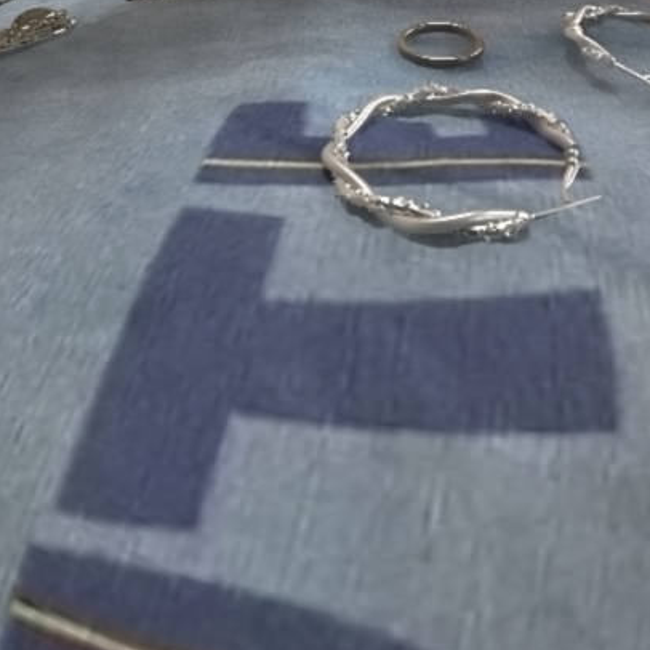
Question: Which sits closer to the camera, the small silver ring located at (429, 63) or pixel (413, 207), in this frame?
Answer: That's pixel (413, 207).

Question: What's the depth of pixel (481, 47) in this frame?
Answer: Around 10.3 centimeters.

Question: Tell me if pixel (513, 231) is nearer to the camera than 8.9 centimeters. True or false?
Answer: true

